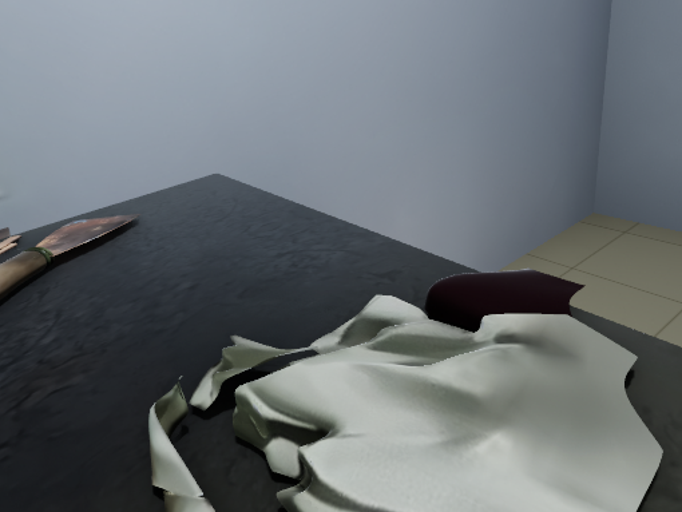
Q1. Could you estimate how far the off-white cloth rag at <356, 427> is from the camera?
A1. 17.4 centimetres

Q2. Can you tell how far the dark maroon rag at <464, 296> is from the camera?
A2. 24.1 centimetres

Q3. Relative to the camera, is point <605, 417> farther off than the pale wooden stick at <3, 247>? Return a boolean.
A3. false

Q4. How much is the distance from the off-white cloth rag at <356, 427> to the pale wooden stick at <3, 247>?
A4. 43.9 centimetres

